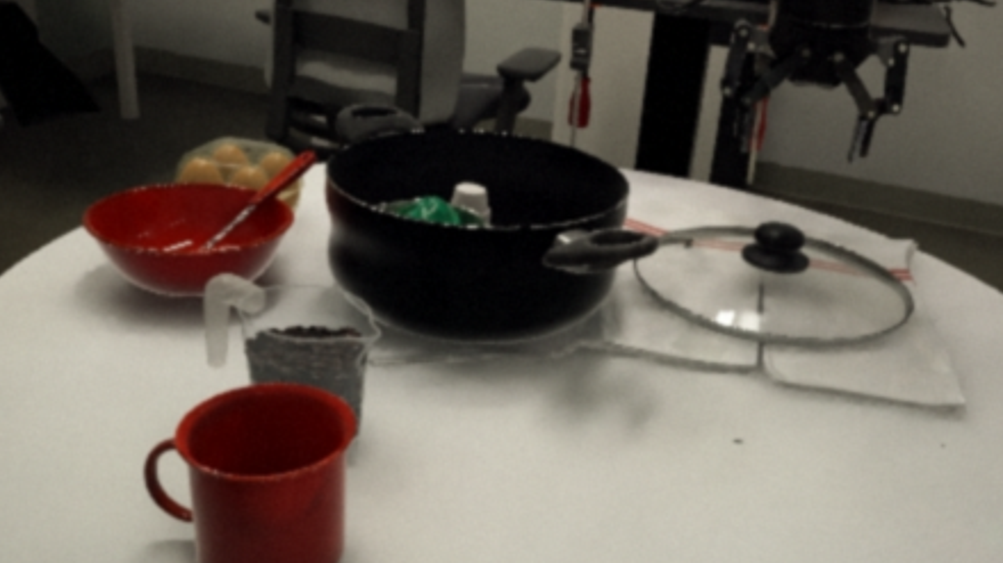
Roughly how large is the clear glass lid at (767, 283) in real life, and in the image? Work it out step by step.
Actual size ≈ 24.0 cm
Edges: (641, 283), (902, 283)
Apparent size = 902 - 641 = 261 px
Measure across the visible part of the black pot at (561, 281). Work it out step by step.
Actual size ≈ 22.7 cm
Edges: (326, 204), (617, 266)
Apparent size = √((617 - 326)² + (266 - 204)²) = 298 px
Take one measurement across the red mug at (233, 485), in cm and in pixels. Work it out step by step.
Actual size ≈ 11.0 cm
Edges: (143, 477), (346, 497)
Apparent size = √((346 - 143)² + (497 - 477)²) = 204 px
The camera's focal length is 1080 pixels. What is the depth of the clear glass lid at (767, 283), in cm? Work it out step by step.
Depth = focal length × actual size / apparent size = 1080 × 24.0 / 261 = 99.3 cm
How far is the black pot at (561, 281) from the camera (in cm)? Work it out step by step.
Depth = focal length × actual size / apparent size = 1080 × 22.7 / 298 = 82.3 cm
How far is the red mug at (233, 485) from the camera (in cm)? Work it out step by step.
Depth = focal length × actual size / apparent size = 1080 × 11.0 / 204 = 58.2 cm
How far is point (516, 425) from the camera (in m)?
0.73
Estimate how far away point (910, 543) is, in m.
0.65
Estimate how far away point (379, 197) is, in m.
0.94
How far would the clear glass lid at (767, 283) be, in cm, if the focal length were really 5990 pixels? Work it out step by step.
Depth = focal length × actual size / apparent size = 5990 × 24.0 / 261 = 550.8 cm
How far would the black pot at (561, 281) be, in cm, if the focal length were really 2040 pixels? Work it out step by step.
Depth = focal length × actual size / apparent size = 2040 × 22.7 / 298 = 155.4 cm
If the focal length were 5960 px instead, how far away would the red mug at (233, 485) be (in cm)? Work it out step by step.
Depth = focal length × actual size / apparent size = 5960 × 11.0 / 204 = 321.4 cm
